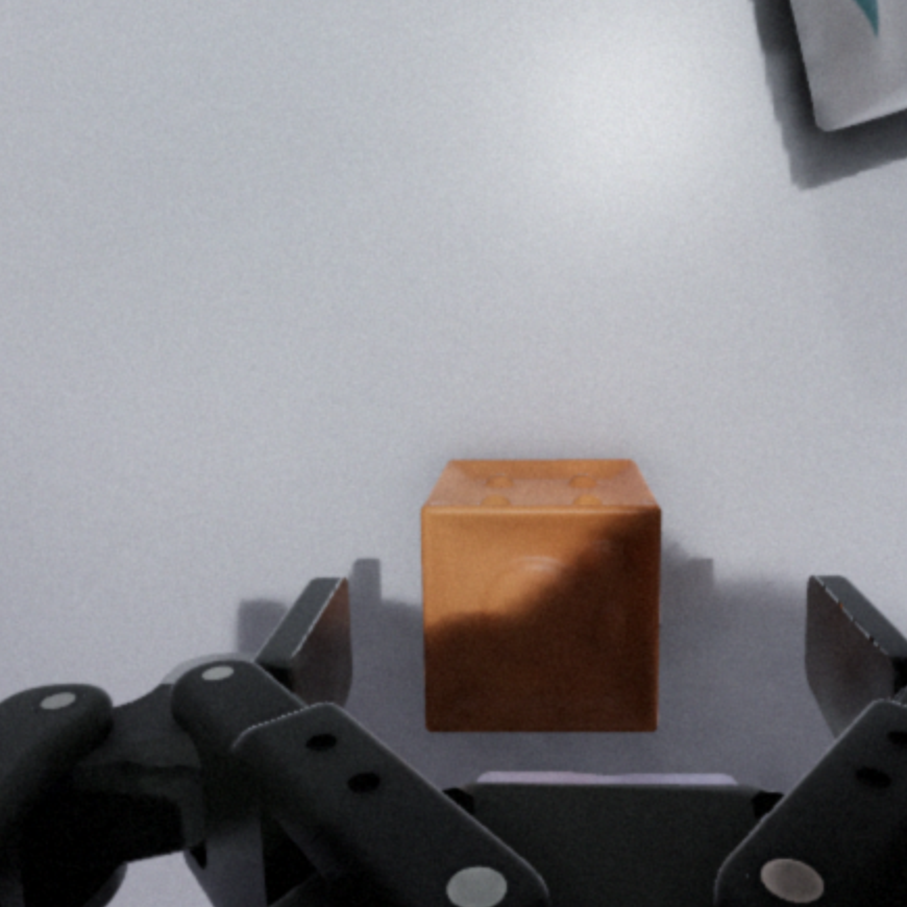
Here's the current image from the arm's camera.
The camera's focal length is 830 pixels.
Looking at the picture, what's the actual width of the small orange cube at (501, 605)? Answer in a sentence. For the small orange cube at (501, 605), the width is 54 millimeters.
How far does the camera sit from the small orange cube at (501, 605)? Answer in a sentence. The camera's distance to the small orange cube at (501, 605) comes out to 188 millimeters.
